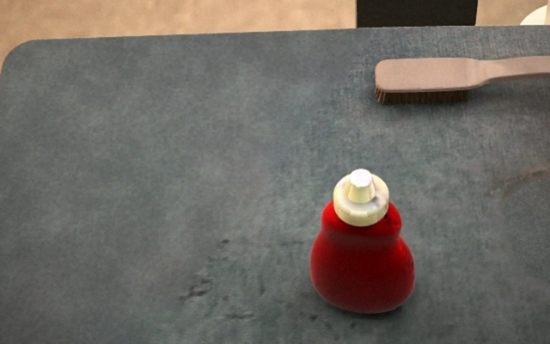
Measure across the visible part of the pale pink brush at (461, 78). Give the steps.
Physical span ~ 4.3 cm
Edge pixels: (461, 57), (463, 101)
Apparent span = sqrt((463 - 461)**2 + (101 - 57)**2) = 44 px
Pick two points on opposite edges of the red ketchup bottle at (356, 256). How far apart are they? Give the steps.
Physical span ~ 8.7 cm
Edge pixels: (310, 256), (413, 257)
Apparent span = sqrt((413 - 310)**2 + (257 - 256)**2) = 103 px
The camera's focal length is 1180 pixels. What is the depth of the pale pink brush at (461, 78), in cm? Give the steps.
Depth = focal length * physical span / apparent span = 1180 * 4.3 / 44 = 115.3 cm
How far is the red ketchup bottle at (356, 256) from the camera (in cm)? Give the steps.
Depth = focal length * physical span / apparent span = 1180 * 8.7 / 103 = 99.7 cm
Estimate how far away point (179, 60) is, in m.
1.23
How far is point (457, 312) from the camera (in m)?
1.04
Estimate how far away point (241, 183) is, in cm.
113.1
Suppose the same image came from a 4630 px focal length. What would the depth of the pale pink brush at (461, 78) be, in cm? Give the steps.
Depth = focal length * physical span / apparent span = 4630 * 4.3 / 44 = 452.5 cm
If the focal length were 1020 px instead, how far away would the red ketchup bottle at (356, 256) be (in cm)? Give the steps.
Depth = focal length * physical span / apparent span = 1020 * 8.7 / 103 = 86.2 cm
